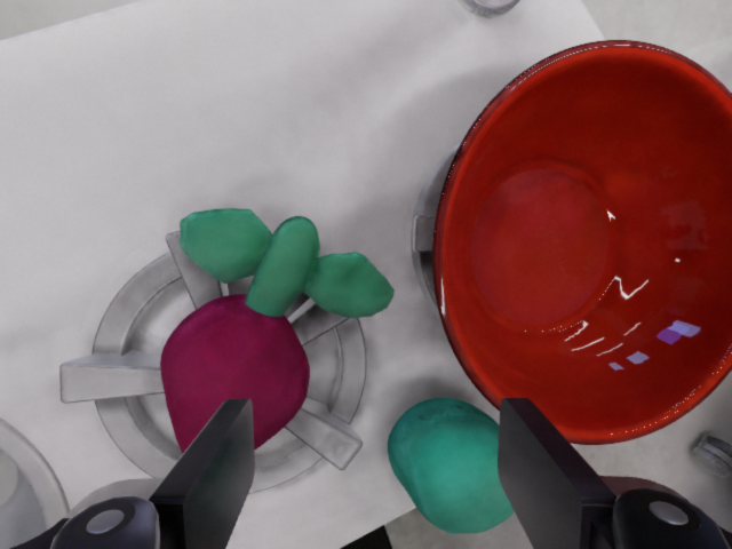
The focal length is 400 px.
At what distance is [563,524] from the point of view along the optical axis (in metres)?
0.067

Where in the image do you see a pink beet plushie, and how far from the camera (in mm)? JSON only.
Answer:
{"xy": [212, 347], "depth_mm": 146}

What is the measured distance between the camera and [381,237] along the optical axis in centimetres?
21.9

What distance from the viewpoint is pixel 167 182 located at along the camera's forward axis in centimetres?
19.5

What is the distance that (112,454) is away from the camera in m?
0.201

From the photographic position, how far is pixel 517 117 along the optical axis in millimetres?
171

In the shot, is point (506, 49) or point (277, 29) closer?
point (277, 29)

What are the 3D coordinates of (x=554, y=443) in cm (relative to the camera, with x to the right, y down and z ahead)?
(3.5, 3.2, 7.5)

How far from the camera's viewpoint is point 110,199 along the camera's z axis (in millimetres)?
191

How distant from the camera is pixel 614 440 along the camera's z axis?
0.545 feet

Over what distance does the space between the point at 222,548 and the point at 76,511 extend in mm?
28

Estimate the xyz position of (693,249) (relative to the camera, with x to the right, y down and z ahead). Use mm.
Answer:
(160, -12, 197)

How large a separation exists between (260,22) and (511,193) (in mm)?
150

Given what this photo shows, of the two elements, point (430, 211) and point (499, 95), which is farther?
point (430, 211)

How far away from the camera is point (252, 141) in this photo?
201 mm

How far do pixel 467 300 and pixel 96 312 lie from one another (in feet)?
0.586

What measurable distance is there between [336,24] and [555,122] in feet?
0.389

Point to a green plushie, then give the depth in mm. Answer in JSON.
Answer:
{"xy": [435, 475], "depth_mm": 182}

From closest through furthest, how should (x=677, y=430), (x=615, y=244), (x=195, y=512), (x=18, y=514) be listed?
(x=195, y=512)
(x=615, y=244)
(x=18, y=514)
(x=677, y=430)
